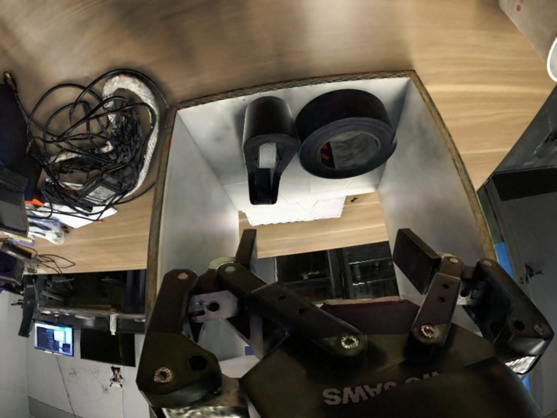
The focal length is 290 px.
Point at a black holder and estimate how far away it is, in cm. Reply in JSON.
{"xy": [260, 118], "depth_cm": 29.1}
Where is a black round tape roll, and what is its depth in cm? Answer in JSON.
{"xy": [334, 117], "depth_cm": 29.6}
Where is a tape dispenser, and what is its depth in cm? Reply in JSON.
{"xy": [263, 168], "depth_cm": 36.7}
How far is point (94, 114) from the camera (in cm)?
29.9
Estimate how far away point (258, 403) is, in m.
0.060
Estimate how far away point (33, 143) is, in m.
0.326
